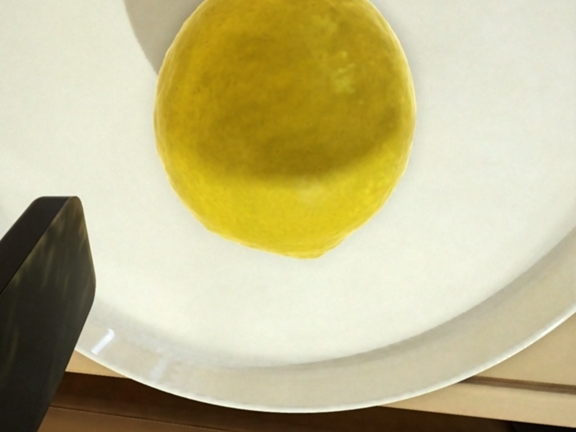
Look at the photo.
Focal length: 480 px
Please report the distance between the lens and the yellow lemon. Roughly is fine. Use a full sentence.
The yellow lemon has a depth from the camera of 10 cm.

Can you confirm the yellow lemon lies to the right of the end effector? (Y/N)
N

How should the TCP move, along its own three axes, to reach the point at column 279, row 9? Roughly is fine. Use a full sentence.
Your fingertips get to the point at column 279, row 9 if you move the hand 1 cm left, 3 cm up and 2 cm forward.

i need the depth for the point at column 347, row 113
Roughly is fine. Use a full sentence.
The range from the camera to the point at column 347, row 113 is 10 cm.

